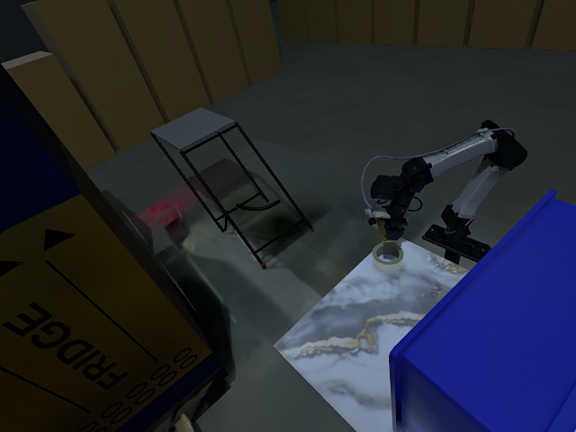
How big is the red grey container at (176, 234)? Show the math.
Physical size ~ 39.7 cm
Edge pixels: (165, 209), (192, 253)
Size in pixels = sqrt((192 - 165)**2 + (253 - 209)**2) = 52 px
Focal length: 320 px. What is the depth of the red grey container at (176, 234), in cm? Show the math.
Distance from the camera = focal length * physical size / size in pixels = 320 * 39.7 / 52 = 244.3 cm
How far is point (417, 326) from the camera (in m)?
0.53
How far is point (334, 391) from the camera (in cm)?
84.8
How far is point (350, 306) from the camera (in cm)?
102.6
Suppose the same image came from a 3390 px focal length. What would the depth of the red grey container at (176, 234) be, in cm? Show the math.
Distance from the camera = focal length * physical size / size in pixels = 3390 * 39.7 / 52 = 2588.1 cm
